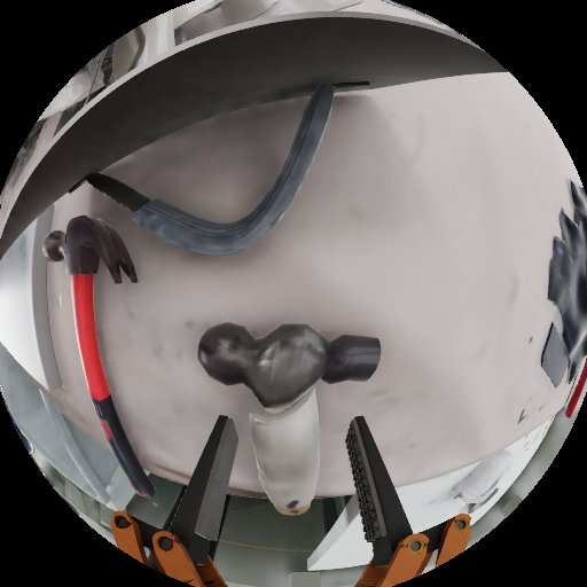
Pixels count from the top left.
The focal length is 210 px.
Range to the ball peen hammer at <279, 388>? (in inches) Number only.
3.3

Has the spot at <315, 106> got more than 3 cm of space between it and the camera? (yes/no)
Yes.

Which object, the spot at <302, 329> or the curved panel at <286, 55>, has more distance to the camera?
spot at <302, 329>

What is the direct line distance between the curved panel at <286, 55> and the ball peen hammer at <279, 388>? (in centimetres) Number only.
11.4

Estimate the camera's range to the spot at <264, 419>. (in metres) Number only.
0.086

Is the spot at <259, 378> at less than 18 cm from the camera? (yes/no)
Yes.

